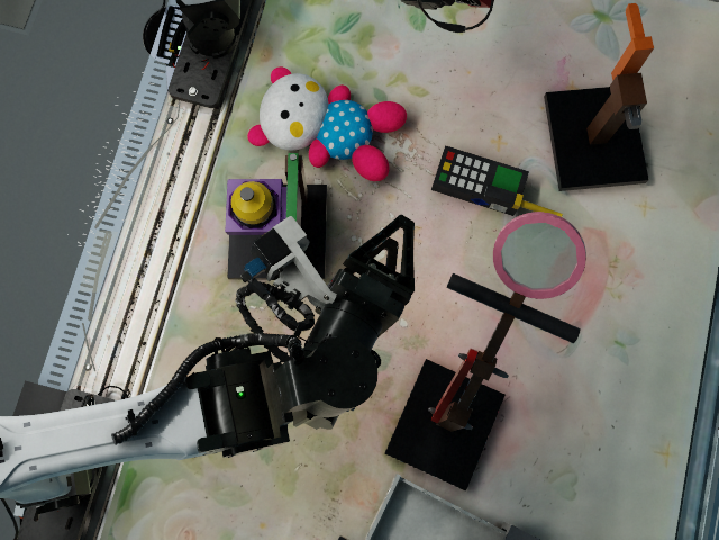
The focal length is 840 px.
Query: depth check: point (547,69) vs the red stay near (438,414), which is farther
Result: Point (547,69)
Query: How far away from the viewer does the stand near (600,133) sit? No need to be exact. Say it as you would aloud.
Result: One hundred eleven centimetres
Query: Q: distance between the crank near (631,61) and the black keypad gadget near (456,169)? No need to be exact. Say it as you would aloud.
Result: Twenty-six centimetres
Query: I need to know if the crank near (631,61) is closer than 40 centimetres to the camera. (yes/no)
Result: No
